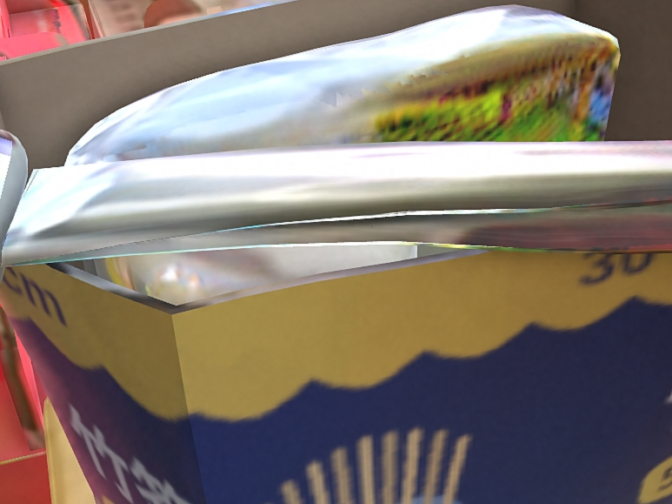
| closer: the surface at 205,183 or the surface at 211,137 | the surface at 205,183 |
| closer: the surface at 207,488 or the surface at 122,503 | the surface at 207,488 |
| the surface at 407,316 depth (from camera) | 196 millimetres |
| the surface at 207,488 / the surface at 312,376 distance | 28 millimetres |
